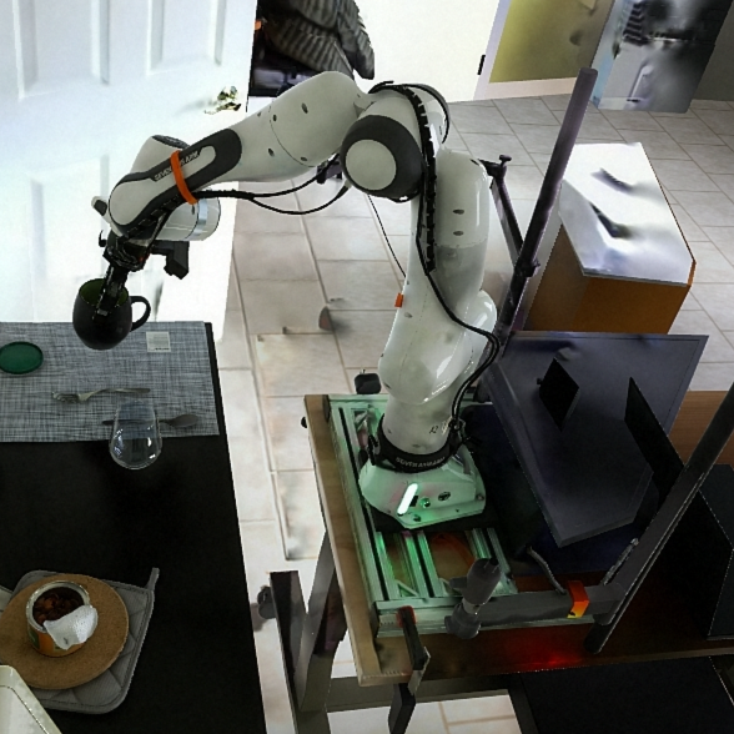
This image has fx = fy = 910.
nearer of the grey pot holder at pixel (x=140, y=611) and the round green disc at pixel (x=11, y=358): grey pot holder
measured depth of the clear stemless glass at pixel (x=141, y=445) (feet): 5.0
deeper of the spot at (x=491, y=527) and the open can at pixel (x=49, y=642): spot at (x=491, y=527)
